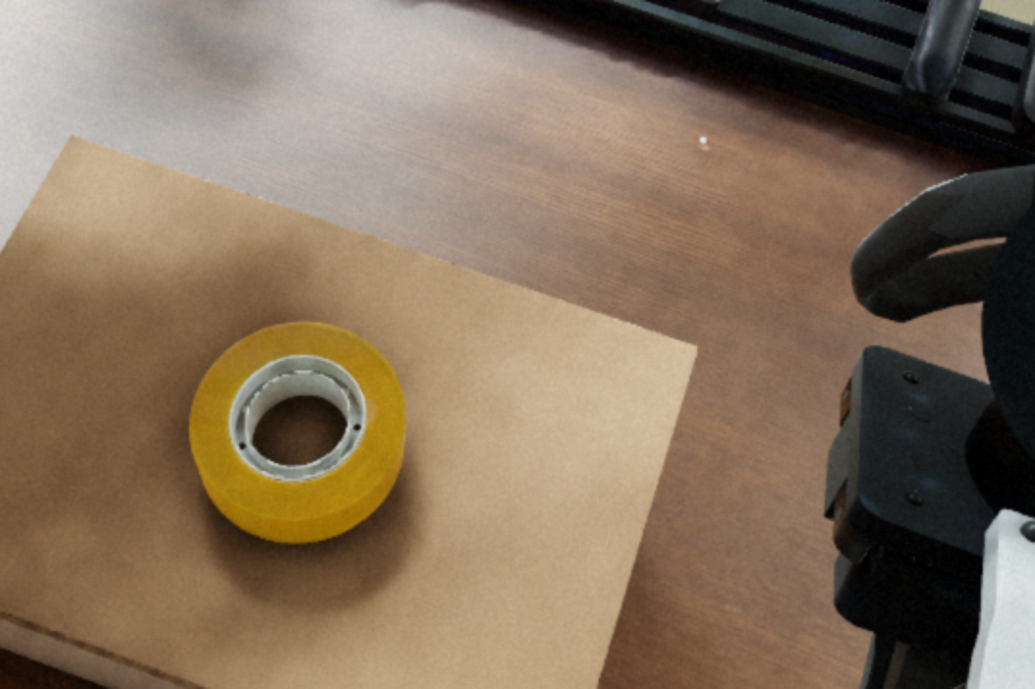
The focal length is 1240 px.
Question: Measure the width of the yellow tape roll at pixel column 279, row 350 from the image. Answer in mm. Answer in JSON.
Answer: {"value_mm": 54}

